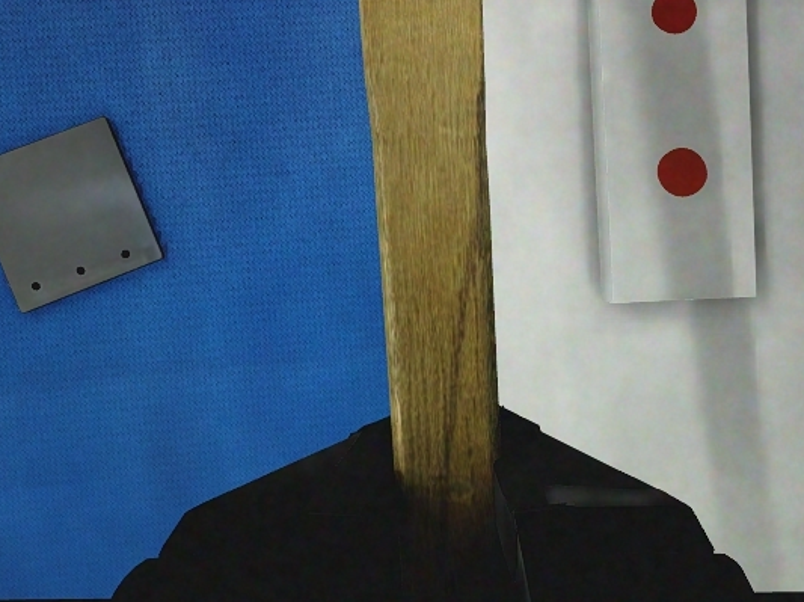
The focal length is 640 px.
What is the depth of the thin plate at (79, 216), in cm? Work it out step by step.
True size ≈ 6.3 cm
Opposite edges: (35, 142), (92, 286)
Size in the image = sqrt((92 - 35)^2 + (286 - 142)^2) = 155 px
Distance from the camera = focal length * true size / size in the image = 640 * 6.3 / 155 = 26.0 cm
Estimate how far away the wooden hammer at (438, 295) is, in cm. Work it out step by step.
True size ≈ 1.9 cm
Opposite edges: (383, 298), (492, 293)
Size in the image = sqrt((492 - 383)^2 + (298 - 293)^2) = 109 px
Distance from the camera = focal length * true size / size in the image = 640 * 1.9 / 109 = 11.2 cm
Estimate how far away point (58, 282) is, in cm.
26.3
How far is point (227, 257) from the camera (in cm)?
26.8
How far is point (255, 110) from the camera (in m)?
0.27
